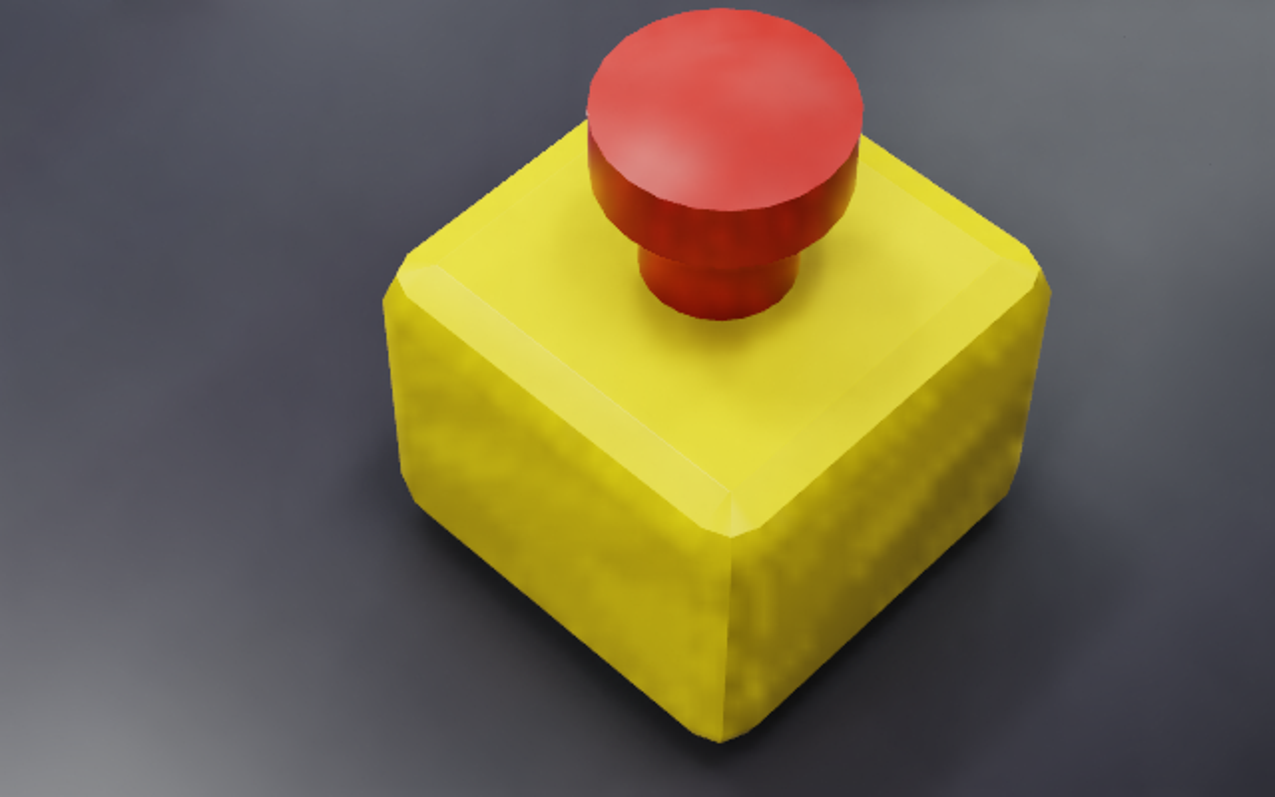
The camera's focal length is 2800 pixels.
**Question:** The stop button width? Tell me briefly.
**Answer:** A grasp on the stop button requires a jaw opening of about 0.088 m.

